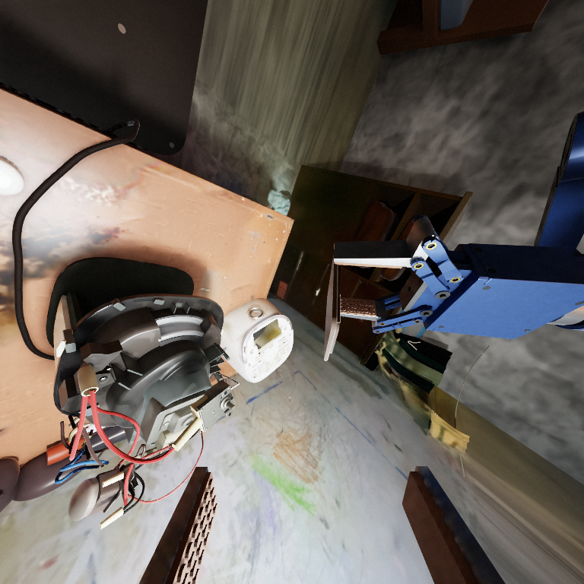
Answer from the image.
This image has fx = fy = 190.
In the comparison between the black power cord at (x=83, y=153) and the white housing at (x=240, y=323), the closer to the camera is the black power cord.
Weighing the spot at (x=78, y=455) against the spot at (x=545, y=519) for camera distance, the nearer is the spot at (x=78, y=455).
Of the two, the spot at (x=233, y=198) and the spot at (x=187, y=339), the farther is the spot at (x=233, y=198).
